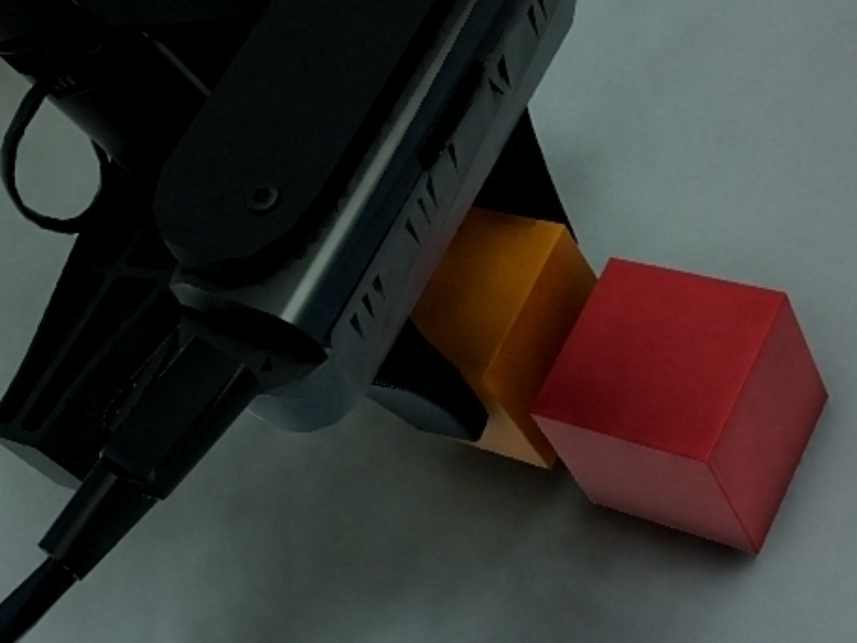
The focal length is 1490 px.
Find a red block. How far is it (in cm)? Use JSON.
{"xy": [703, 420], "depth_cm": 28.4}
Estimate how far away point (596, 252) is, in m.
0.372
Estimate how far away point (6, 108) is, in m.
0.534
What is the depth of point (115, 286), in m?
0.269
